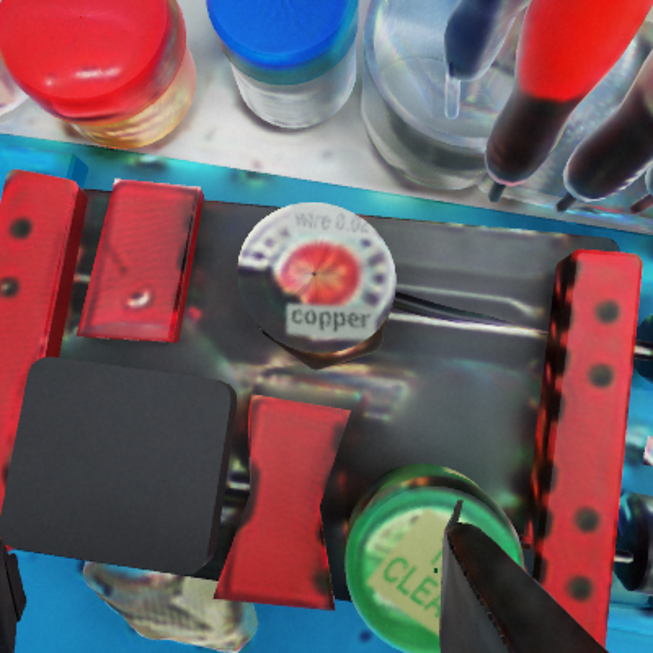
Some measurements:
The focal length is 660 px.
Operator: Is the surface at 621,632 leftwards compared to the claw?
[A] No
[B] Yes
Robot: [A] No
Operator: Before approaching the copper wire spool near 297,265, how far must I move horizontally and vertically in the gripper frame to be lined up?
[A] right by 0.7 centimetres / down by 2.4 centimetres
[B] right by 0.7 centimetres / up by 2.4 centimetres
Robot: [B] right by 0.7 centimetres / up by 2.4 centimetres
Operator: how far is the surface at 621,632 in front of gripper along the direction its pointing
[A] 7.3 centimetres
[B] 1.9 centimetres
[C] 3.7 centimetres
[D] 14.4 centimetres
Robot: [C] 3.7 centimetres
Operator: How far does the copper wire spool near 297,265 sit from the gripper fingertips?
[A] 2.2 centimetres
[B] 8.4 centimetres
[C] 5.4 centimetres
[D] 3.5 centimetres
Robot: [C] 5.4 centimetres
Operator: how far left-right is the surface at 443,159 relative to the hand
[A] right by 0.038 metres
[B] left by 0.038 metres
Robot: [A] right by 0.038 metres
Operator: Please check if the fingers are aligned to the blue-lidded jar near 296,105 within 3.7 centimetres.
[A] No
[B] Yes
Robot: [A] No
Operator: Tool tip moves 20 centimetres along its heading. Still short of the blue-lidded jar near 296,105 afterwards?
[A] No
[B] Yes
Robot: [A] No
